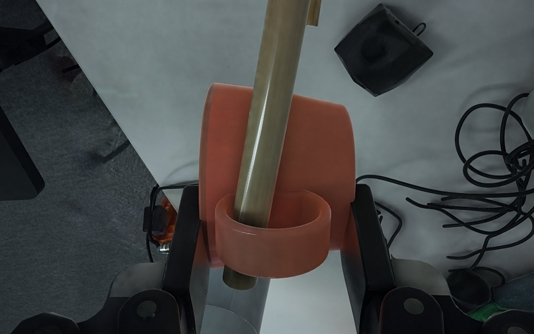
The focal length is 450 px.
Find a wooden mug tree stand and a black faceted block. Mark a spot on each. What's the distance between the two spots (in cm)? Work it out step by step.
Wooden mug tree stand: pixel (250, 186), depth ≈ 10.1 cm
Black faceted block: pixel (388, 49), depth ≈ 36.0 cm
Difference in the image plane ≈ 14.2 cm
Depth difference = 36.0 − 10.1 = 25.9 cm
Total distance = √(difference in the image plane² + depth difference²) = √(14.2² + 25.9²) = 29.5 cm
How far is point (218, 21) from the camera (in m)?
0.423
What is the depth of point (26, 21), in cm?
127.6
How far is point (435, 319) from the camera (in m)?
0.087
